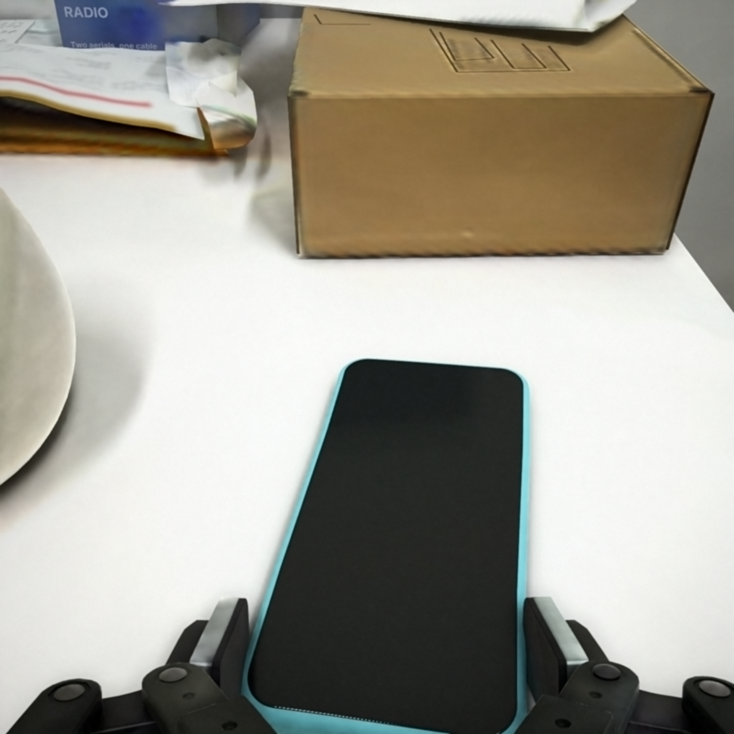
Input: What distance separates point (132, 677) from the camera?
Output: 19.5 cm
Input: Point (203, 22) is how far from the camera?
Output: 58.3 cm
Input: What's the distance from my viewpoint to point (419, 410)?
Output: 25.7 cm
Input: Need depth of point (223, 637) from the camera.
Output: 16.6 cm
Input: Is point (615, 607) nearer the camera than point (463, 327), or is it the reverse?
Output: point (615, 607)
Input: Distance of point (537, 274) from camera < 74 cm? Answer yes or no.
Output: yes
